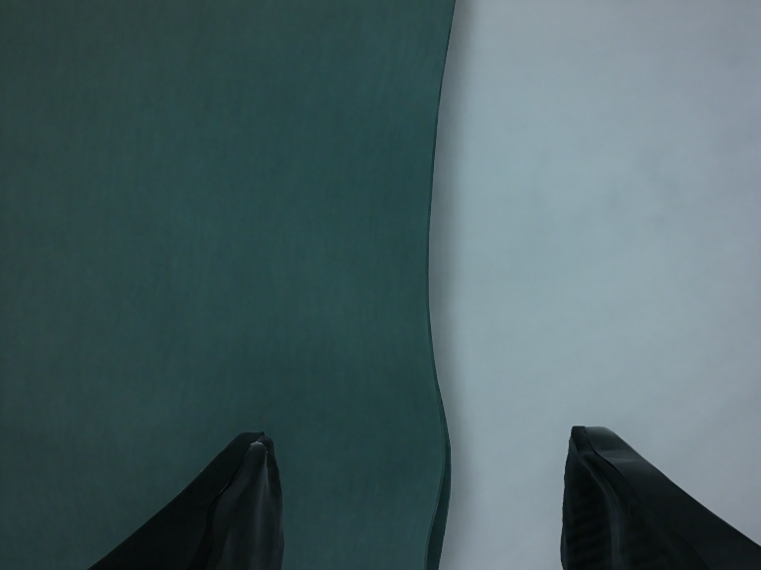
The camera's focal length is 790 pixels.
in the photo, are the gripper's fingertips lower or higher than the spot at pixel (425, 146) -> The gripper's fingertips are lower in the photo.
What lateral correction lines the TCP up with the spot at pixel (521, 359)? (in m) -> Estimate: 0.020 metres right.
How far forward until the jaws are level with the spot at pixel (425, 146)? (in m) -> Around 0.045 metres forward.
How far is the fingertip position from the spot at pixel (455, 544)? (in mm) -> Around 65 millimetres to the spot at pixel (455, 544).
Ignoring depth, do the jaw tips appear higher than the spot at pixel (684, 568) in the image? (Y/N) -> Y.
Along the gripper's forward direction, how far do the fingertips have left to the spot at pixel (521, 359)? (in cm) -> 5.0 centimetres from the fingertips.
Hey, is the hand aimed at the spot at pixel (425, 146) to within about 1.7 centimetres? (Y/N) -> N.
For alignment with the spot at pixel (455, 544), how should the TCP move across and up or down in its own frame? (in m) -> Go 0.008 metres right and 0.047 metres down.
